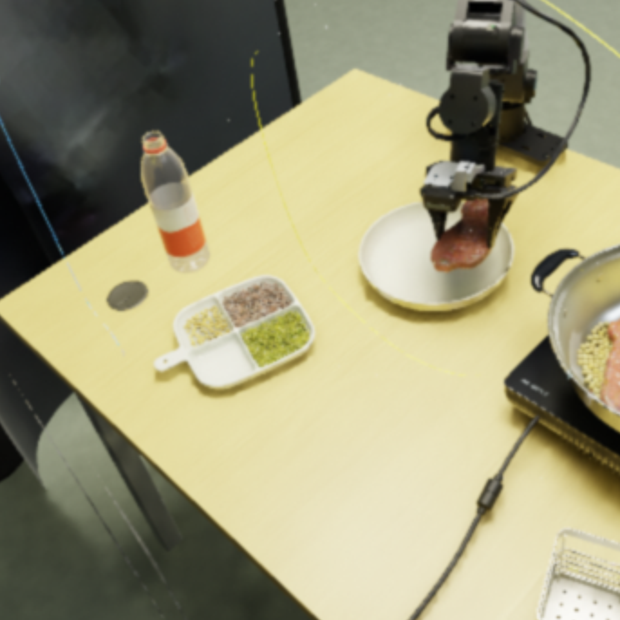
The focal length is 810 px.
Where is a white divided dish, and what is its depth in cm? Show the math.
Location: (273, 324)
Endpoints: (157, 370), (300, 305)
Size in the image = √((300 − 157)² + (370 − 305)²) = 157 px
Physical size ≈ 20.6 cm
Depth = focal length × physical size / size in the image = 810 × 20.6 / 157 = 106.3 cm
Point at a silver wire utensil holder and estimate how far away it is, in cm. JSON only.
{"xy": [601, 593], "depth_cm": 78.0}
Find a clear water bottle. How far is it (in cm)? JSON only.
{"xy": [192, 237], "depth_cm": 115.2}
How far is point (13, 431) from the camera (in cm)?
179.0
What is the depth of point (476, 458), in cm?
91.3
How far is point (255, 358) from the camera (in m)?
1.044
